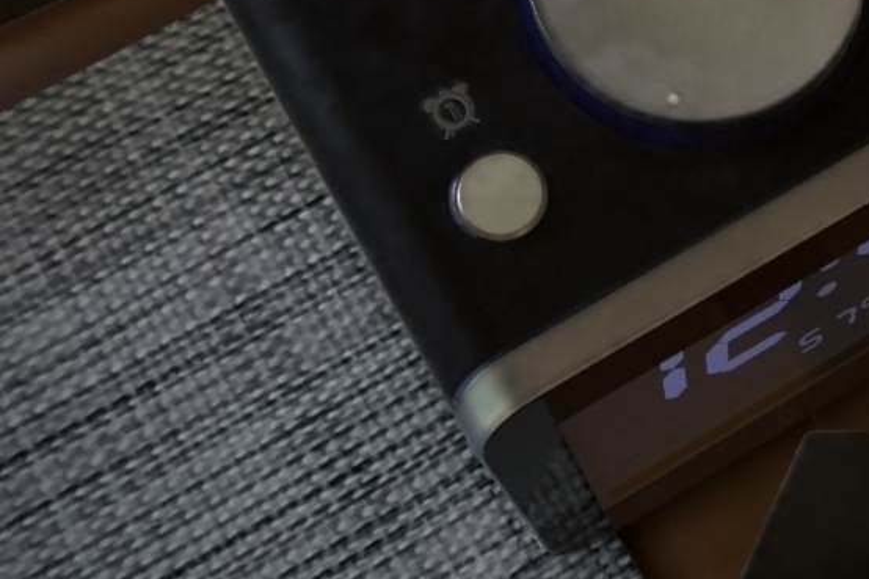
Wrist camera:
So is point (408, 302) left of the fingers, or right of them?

left

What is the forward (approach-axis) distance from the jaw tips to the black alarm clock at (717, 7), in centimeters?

~8.3 cm

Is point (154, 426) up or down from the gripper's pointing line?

down

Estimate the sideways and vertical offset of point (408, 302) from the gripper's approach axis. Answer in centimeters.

left: 3.7 cm and down: 1.7 cm

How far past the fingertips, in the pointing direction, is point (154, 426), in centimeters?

~11.5 cm

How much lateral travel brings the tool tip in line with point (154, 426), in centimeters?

left: 8.3 cm

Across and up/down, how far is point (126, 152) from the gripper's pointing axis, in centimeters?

left: 9.1 cm and down: 2.0 cm

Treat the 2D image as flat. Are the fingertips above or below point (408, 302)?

below

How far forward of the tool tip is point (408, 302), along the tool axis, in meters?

~0.070 m

